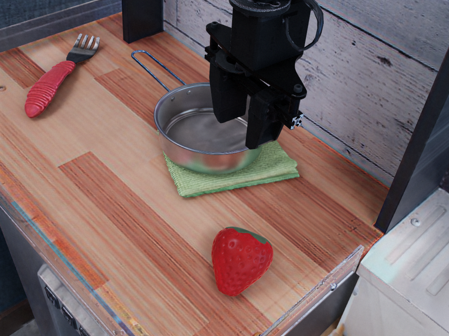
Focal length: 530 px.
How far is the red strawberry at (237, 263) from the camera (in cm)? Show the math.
True size ≈ 4.5 cm
Edges: (226, 294), (250, 231)
Size in the image = √((250 - 226)² + (294 - 231)²) = 67 px
Distance from the camera = focal length · true size / size in the image = 530 · 4.5 / 67 = 35.6 cm
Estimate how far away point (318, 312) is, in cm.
42.0
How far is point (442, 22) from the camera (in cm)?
34.7
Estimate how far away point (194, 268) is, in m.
0.375
